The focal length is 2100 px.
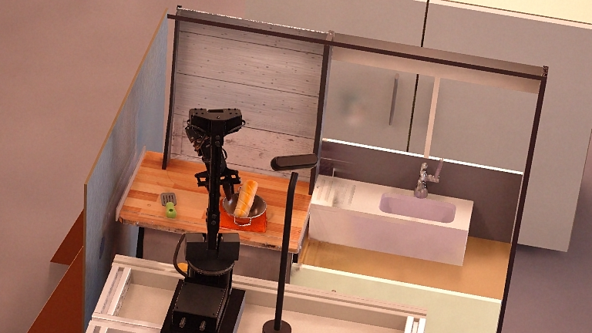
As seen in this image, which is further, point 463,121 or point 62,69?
point 62,69

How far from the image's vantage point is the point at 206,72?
4.519 metres

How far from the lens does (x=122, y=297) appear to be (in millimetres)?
4312

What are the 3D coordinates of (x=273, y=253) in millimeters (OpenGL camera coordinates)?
(-49, -187, -4480)

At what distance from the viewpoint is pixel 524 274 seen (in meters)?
5.272

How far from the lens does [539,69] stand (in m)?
4.377

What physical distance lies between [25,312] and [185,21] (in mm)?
971

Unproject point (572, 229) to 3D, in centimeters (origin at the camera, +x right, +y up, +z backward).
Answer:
(69.4, -15.8, -527.3)

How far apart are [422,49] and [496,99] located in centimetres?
71.3

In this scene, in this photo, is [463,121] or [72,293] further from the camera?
[463,121]

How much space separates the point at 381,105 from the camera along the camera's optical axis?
16.877 ft

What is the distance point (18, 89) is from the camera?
226.81 inches

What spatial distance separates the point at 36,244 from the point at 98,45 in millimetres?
945

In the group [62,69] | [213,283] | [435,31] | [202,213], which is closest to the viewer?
[213,283]

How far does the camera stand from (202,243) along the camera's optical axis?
419.1 centimetres

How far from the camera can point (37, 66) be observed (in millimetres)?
5863

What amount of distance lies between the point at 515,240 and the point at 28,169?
4.860 feet
